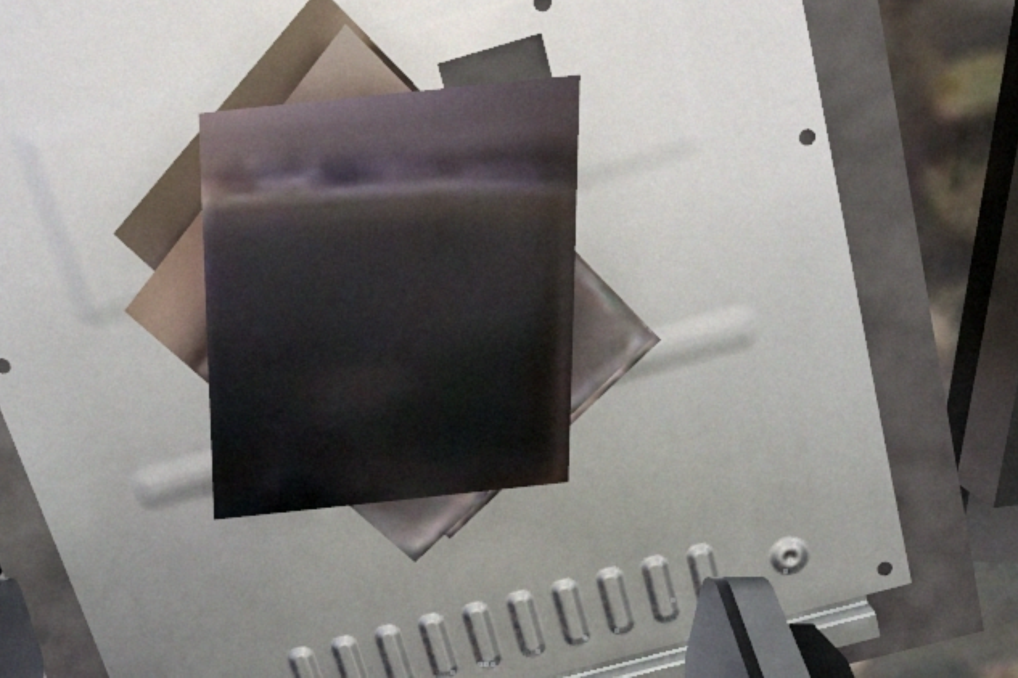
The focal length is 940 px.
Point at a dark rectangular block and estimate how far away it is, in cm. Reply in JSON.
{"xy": [372, 370], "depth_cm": 18.6}
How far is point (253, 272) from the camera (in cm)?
18.2
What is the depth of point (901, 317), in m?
0.264
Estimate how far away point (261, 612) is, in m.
0.282
